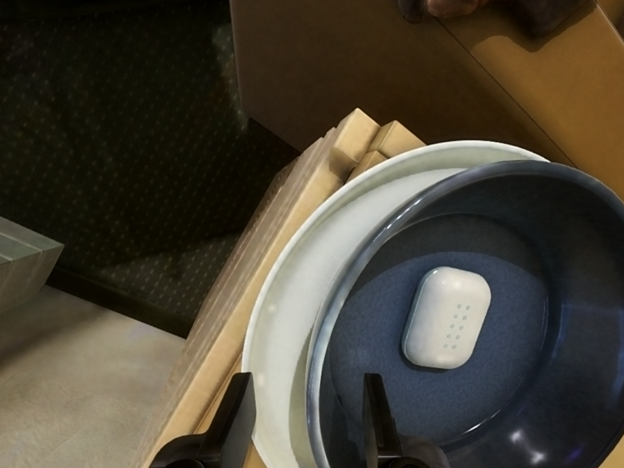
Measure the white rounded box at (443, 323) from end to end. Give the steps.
Physical size ≈ 5.8 cm
Edge pixels: (430, 367), (461, 270)
Size in the image = √((461 − 430)² + (367 − 270)²) = 102 px
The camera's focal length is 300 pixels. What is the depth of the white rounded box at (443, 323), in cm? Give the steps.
Depth = focal length × physical size ÷ size in the image = 300 × 5.8 ÷ 102 = 17.1 cm
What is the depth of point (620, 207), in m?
0.134
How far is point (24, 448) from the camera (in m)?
0.375
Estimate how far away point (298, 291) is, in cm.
17.2
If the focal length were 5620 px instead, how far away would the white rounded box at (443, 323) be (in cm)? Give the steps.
Depth = focal length × physical size ÷ size in the image = 5620 × 5.8 ÷ 102 = 319.6 cm
